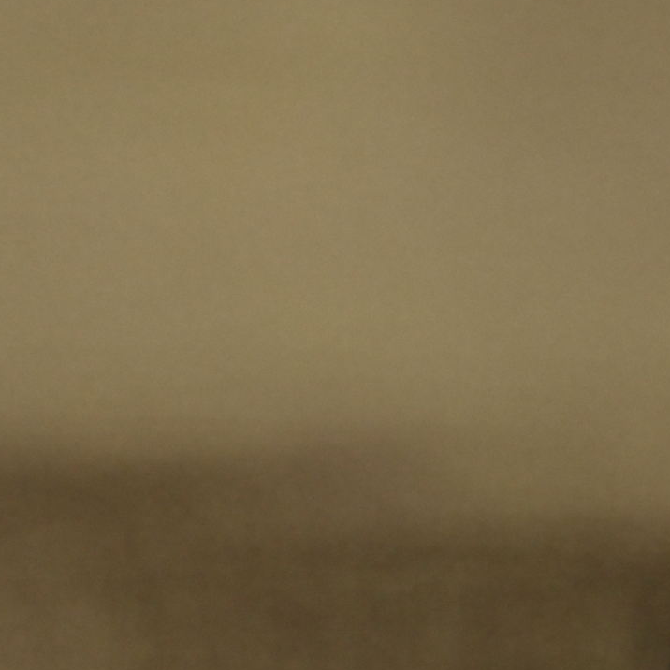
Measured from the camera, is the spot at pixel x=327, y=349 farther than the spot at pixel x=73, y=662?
No.
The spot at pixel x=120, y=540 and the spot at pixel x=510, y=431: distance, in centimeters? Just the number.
3.5
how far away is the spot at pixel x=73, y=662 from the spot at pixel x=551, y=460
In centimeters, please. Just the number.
5.1
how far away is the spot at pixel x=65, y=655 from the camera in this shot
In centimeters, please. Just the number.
10.5
